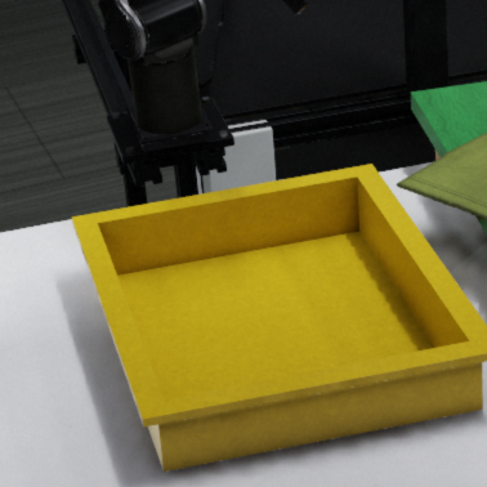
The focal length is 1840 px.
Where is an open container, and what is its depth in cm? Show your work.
Pixel: (251, 340)
Edges: (114, 345), (453, 279)
Span in the image = √((453 - 114)² + (345 - 279)²) = 345 px
Physical span ≈ 30.3 cm
Depth = focal length × physical span / span in the image = 1840 × 30.3 / 345 = 161.6 cm
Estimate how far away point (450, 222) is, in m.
1.84
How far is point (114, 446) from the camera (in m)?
1.55
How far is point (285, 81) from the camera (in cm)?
220.1
